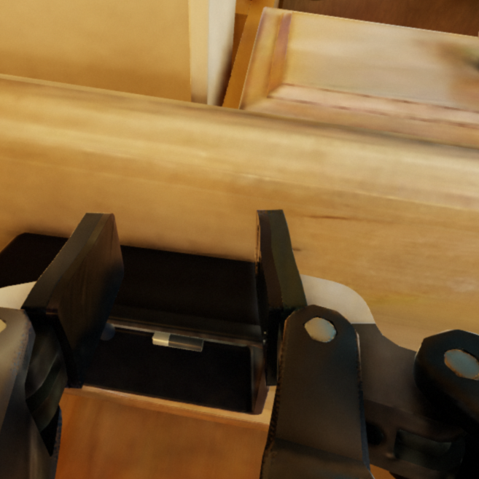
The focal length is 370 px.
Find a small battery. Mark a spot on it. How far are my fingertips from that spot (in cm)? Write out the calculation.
Where the fingertips would meet: pixel (188, 237), depth ≈ 10.5 cm
Small battery: pixel (180, 341), depth ≈ 31.1 cm
Forward = object depth − fingertip depth = 31.1 − 10.5 = 20.6 cm
Right of the fingertips ≈ -3.0 cm
Down from the fingertips ≈ 10.6 cm
Distance = √(forward² + right² + down²) = √(20.6² + (-3.0)² + 10.6²) = 23.4 cm
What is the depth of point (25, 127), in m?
0.161
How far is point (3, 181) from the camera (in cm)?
18.7
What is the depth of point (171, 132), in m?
0.157
